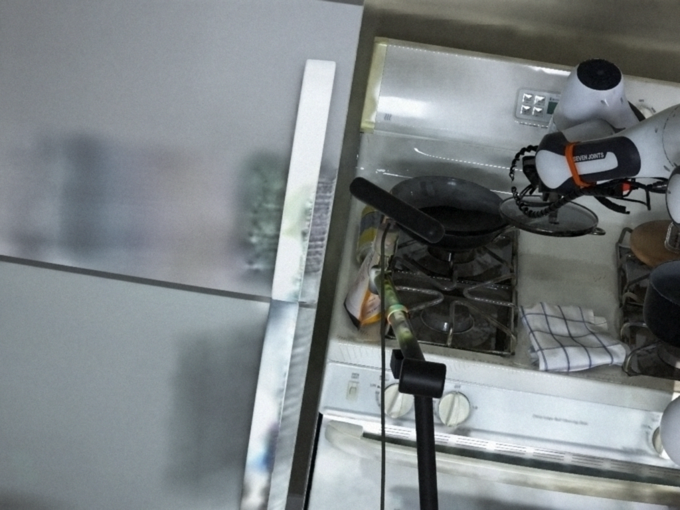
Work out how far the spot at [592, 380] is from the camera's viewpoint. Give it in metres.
4.12

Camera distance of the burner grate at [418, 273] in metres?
4.30

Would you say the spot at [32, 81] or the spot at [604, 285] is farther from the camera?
spot at [604, 285]

